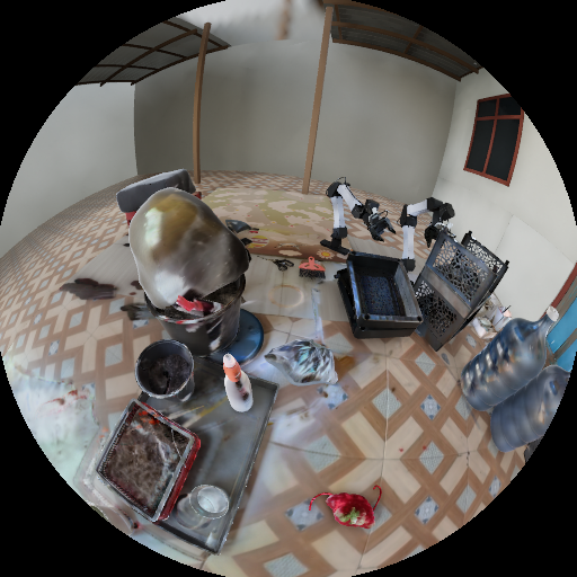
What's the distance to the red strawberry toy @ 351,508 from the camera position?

The red strawberry toy @ 351,508 sits about 27.1 cm away.

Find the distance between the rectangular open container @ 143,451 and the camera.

I'd estimate 31.7 cm.

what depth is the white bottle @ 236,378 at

About 40.4 cm from the camera.

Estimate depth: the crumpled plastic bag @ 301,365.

52.4 cm.

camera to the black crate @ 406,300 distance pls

The depth is 80.5 cm.

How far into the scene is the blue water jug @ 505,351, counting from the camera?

Maybe 39.3 cm.

